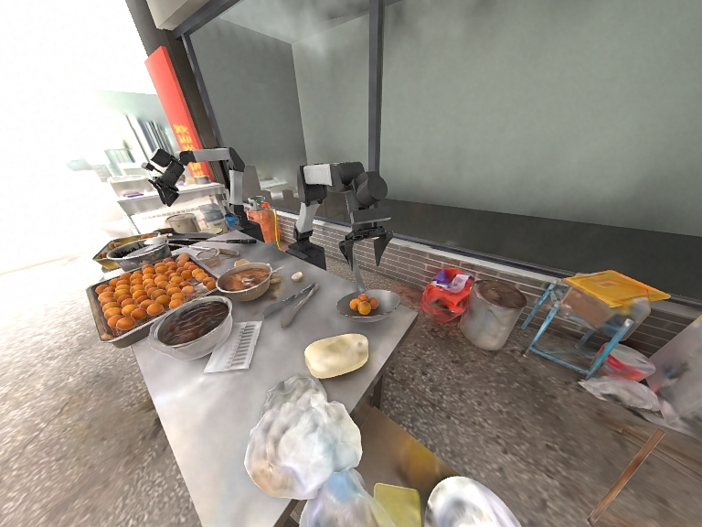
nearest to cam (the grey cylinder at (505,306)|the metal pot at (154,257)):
metal pot
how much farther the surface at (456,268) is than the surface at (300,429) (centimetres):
132
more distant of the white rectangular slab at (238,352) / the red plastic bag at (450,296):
red plastic bag
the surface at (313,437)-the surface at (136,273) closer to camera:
surface at (313,437)
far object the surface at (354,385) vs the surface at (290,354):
surface at (290,354)
